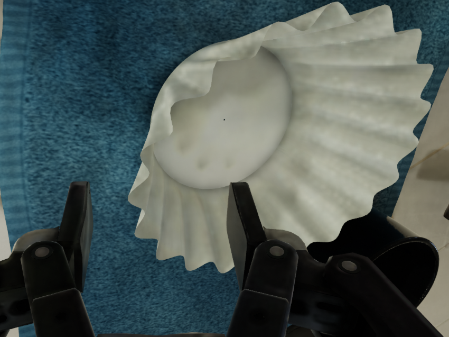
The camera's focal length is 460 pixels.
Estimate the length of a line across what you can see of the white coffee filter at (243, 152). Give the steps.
Real size ~ 13.8 cm
Endpoints: (129, 192), (422, 90)
Apparent size = sqrt((422 - 129)**2 + (192 - 90)**2) = 310 px
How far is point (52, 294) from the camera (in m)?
0.111
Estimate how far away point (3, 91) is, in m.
0.218
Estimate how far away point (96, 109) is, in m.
0.235
